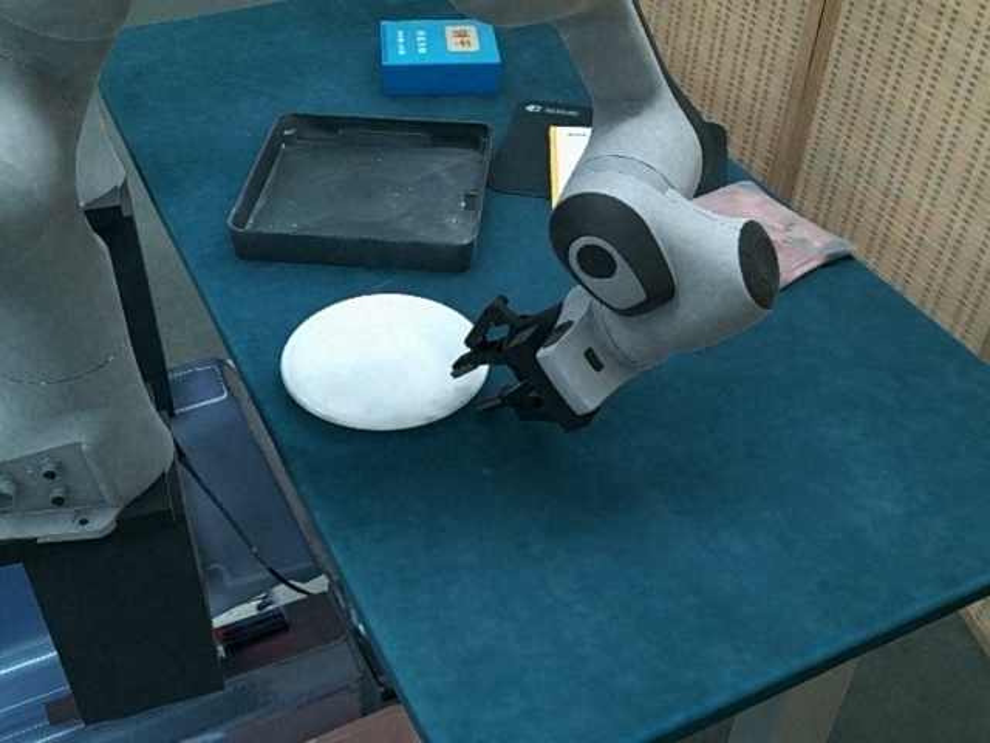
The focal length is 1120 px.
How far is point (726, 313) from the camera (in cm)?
84.1
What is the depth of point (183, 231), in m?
1.316
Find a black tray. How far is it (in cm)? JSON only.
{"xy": [375, 219], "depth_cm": 133.8}
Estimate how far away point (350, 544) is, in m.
0.963
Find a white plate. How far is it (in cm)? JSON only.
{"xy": [399, 345], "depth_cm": 116.5}
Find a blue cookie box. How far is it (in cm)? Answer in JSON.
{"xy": [467, 45], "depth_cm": 160.2}
